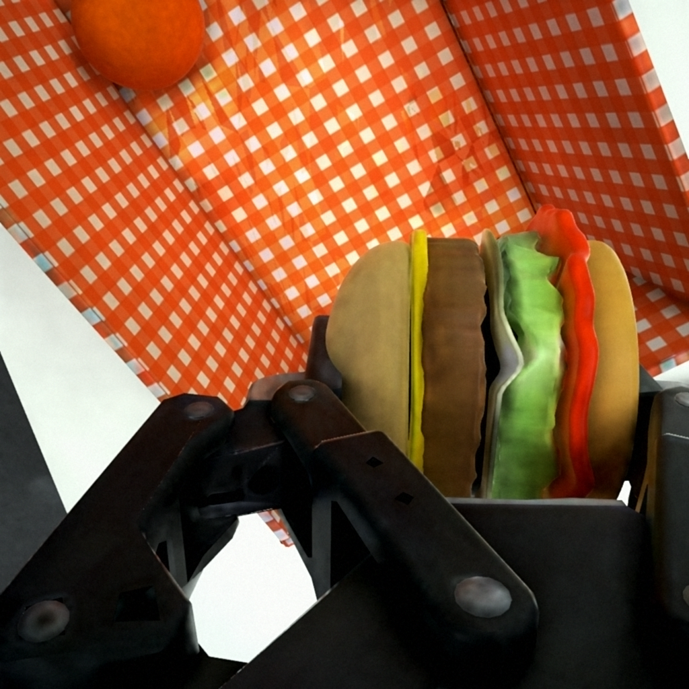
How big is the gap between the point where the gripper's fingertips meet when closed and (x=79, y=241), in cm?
12.6

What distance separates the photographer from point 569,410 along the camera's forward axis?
123 millimetres

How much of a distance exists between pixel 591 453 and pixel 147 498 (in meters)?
0.083

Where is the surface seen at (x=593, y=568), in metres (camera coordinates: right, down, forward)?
(0.033, 0.030, 0.089)

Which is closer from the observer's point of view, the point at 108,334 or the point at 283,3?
the point at 108,334

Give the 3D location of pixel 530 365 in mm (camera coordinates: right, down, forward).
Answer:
(35, 4, 126)

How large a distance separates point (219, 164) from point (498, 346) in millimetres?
190

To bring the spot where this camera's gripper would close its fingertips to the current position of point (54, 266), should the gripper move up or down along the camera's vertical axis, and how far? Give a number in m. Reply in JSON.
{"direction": "up", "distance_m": 0.025}

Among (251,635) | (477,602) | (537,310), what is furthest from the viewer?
(251,635)

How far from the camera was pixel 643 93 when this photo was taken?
0.187 m

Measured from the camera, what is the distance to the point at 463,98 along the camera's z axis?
0.907 feet

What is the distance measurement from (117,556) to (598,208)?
219 mm

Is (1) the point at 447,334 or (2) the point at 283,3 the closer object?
(1) the point at 447,334

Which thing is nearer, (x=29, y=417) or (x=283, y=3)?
(x=283, y=3)

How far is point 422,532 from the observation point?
3.32 inches

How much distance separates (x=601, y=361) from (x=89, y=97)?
0.214 m

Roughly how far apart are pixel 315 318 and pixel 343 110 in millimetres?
146

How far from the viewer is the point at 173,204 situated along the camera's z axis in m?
0.274

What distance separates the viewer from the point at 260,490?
0.124 meters

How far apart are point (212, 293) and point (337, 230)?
64 mm

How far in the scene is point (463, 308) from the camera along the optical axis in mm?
132

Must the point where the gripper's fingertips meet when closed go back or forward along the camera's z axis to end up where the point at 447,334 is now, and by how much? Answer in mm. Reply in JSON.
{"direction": "back", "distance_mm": 43}

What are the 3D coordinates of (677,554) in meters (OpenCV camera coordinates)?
(0.041, 0.026, 0.082)

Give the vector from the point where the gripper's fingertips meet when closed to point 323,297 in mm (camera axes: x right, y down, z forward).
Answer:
(-38, -23, 138)

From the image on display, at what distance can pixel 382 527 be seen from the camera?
8.6 centimetres

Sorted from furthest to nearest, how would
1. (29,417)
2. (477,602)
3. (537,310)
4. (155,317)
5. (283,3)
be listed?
(29,417) → (283,3) → (155,317) → (537,310) → (477,602)

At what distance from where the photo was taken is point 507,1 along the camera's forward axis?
21.9 cm
